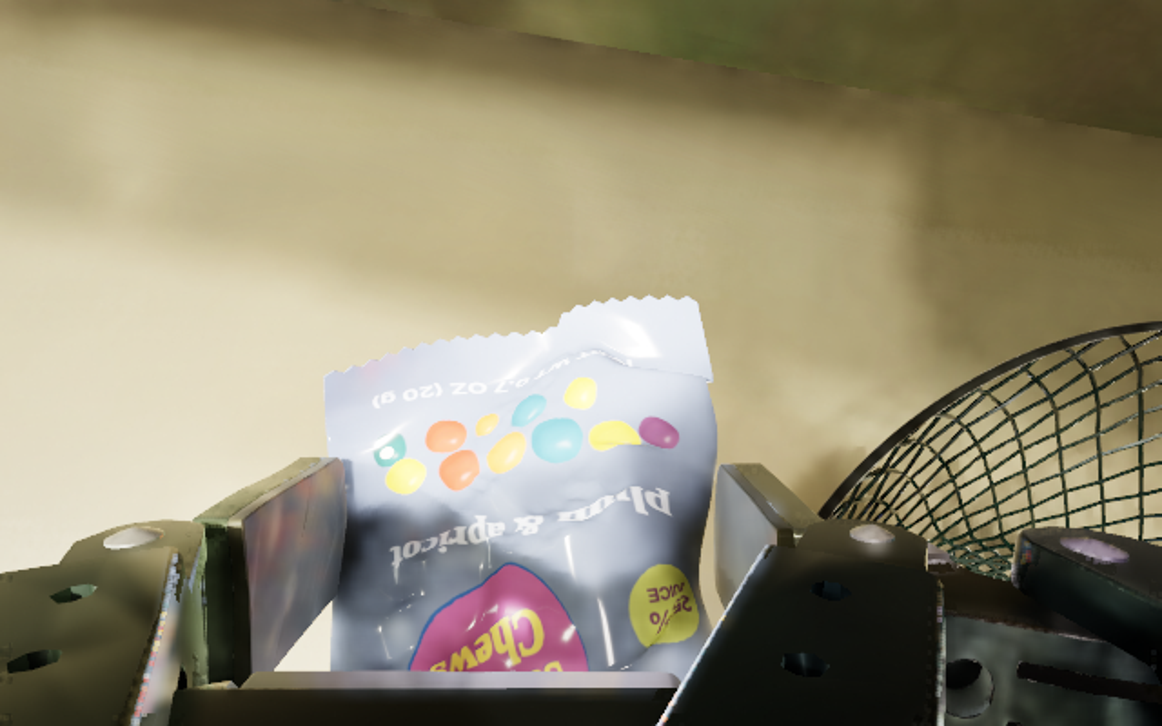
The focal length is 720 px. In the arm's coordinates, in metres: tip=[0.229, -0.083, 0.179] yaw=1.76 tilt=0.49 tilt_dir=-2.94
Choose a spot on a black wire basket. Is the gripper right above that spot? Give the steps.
Black wire basket: pixel (856, 480)
Spot straight below the gripper: (560, 593)
Error right in the picture: about 0.064 m
Error up in the picture: about 0.011 m
Picture right, in the arm's axes = (cos(yaw), sin(yaw)) = (cos(1.76), sin(1.76)) = (-0.188, 0.982)
Picture up, in the arm's axes = (-sin(yaw), cos(yaw)) = (-0.982, -0.188)
Move = error right * picture right + error up * picture up = 0.064 * (-0.188, 0.982) + 0.011 * (-0.982, -0.188) = (-0.023, 0.061) m
New position = tip + move = (0.229, -0.083) + (-0.023, 0.061) = (0.206, -0.022) m
Distance to move = sqrt((-0.023)^2 + 0.061^2) = 0.065 m
Lined up (within 0.02 m)? 0.065 >= 0.02, so no
